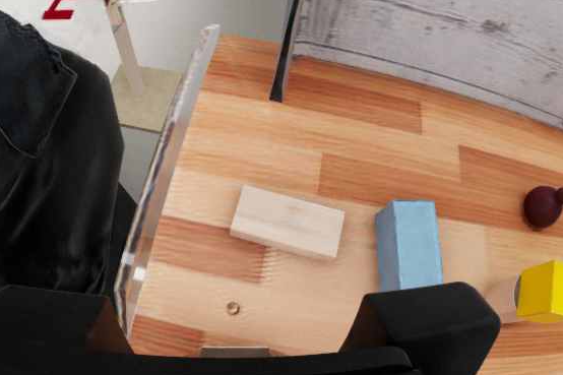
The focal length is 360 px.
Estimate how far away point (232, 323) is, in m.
0.18
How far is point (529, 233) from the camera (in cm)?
20.7
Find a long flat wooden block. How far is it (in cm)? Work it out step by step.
Pixel: (312, 220)
Edge pixels: (235, 209), (340, 238)
Size in the image = √((340 - 235)² + (238 - 209)²) = 109 px
Real size ≈ 6.0 cm
Depth = focal length · real size / size in the image = 360 · 6.0 / 109 = 19.8 cm
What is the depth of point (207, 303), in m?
0.19
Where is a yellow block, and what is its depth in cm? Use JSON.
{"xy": [542, 298], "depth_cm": 13.8}
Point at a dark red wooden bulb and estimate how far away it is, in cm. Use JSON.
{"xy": [545, 211], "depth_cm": 19.2}
